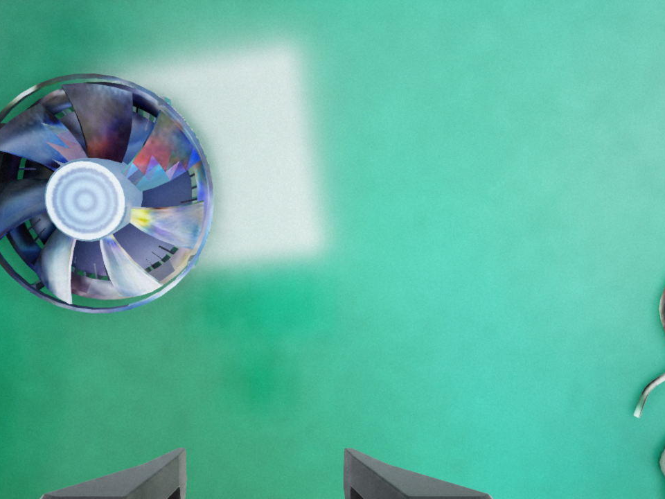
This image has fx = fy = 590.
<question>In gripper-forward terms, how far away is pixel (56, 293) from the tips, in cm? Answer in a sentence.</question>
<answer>Ignoring sideways offset, pixel (56, 293) is ahead of the fingertips along the approach axis by 4.6 cm.</answer>
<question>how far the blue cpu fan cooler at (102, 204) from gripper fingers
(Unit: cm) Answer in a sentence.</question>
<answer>The Euclidean distance from the gripper fingertips to the blue cpu fan cooler at (102, 204) is 10.9 cm.</answer>
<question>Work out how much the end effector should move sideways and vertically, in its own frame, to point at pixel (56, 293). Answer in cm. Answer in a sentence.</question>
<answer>The alignment correction needed for pixel (56, 293) in gripper coordinates is 8.3 cm to the left and 4.8 cm up.</answer>
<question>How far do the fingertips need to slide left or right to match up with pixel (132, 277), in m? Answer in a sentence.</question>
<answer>With respect to the gripper tips, the lateral displacement of pixel (132, 277) is 0.053 m to the left.</answer>
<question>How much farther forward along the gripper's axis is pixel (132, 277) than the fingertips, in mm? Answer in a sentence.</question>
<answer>The approach-axis offset between the TCP and pixel (132, 277) is 47 mm.</answer>
